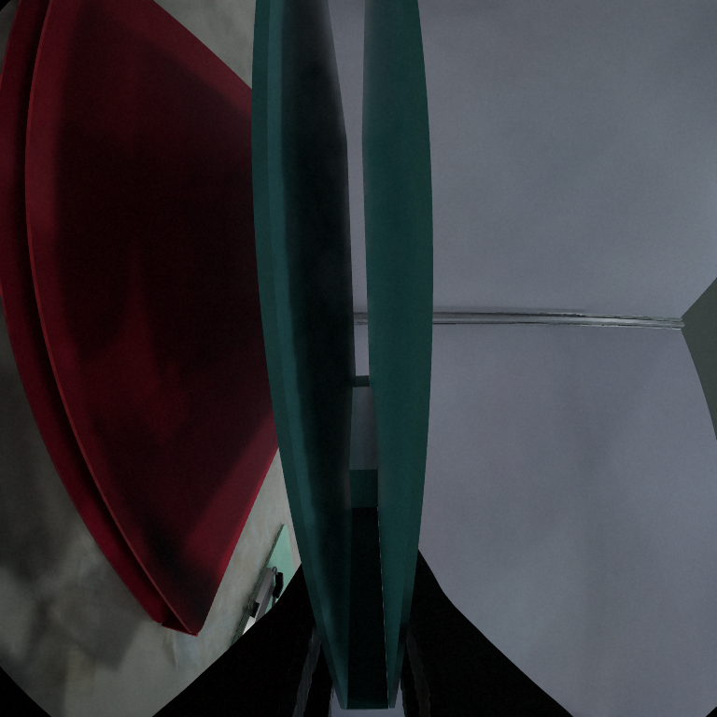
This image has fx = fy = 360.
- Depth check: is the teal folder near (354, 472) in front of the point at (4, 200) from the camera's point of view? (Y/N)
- N
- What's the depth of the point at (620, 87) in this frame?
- about 27.1 cm
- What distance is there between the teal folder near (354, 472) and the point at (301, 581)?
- about 10.0 cm
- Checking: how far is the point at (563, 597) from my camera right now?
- about 46.9 cm
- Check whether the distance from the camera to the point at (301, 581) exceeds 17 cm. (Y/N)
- N
